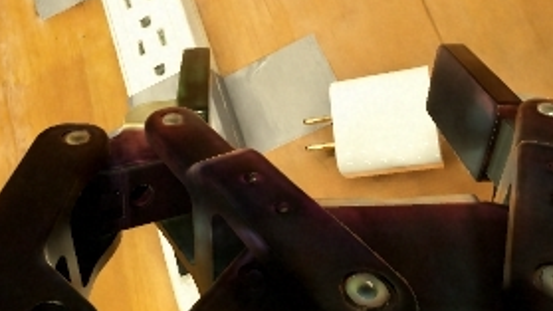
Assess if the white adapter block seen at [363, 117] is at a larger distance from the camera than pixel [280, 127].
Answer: Nope
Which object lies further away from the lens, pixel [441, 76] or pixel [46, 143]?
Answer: pixel [441, 76]
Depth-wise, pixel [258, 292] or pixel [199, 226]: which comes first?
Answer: pixel [258, 292]
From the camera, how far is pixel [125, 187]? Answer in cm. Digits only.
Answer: 10.9
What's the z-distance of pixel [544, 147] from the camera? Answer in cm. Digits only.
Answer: 10.0
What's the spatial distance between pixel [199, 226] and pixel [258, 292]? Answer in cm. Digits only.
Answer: 2.4
